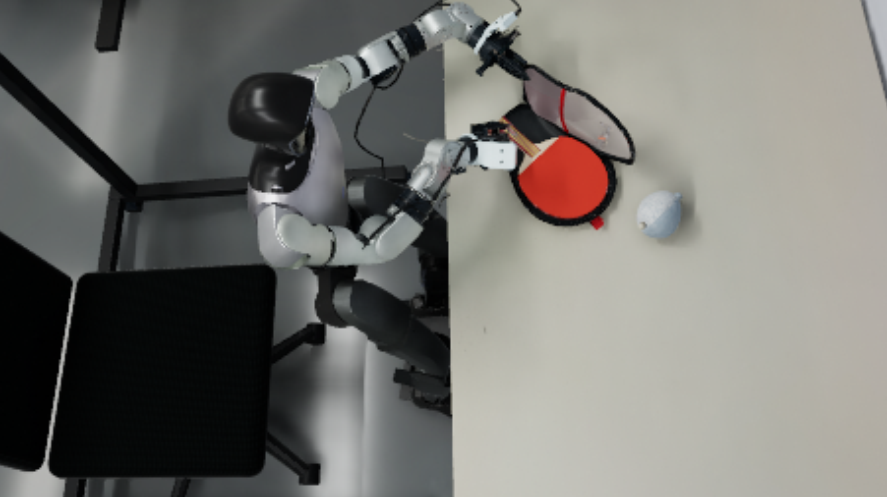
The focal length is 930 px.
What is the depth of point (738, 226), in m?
1.657
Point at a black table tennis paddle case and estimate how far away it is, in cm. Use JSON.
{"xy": [602, 134], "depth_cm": 168.8}
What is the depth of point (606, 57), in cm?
185.3
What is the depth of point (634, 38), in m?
1.859
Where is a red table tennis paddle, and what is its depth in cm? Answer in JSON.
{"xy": [571, 185], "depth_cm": 173.2}
